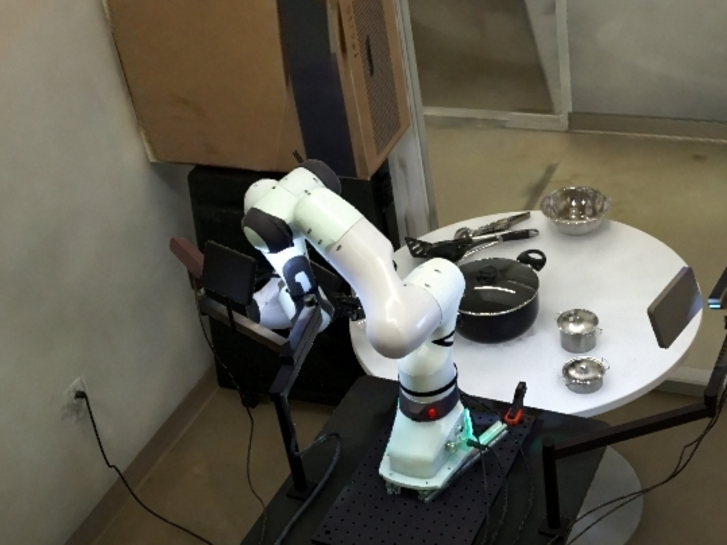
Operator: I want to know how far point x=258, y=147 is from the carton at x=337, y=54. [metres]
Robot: 0.43 m
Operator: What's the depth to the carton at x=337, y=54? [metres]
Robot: 2.99 m
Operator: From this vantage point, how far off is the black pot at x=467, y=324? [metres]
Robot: 2.78 m
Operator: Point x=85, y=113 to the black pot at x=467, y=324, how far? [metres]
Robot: 1.27 m
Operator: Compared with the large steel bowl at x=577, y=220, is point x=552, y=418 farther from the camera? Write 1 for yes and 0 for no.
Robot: 0
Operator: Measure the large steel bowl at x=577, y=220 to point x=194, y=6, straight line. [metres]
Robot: 1.19 m
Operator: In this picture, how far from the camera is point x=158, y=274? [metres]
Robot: 3.64 m
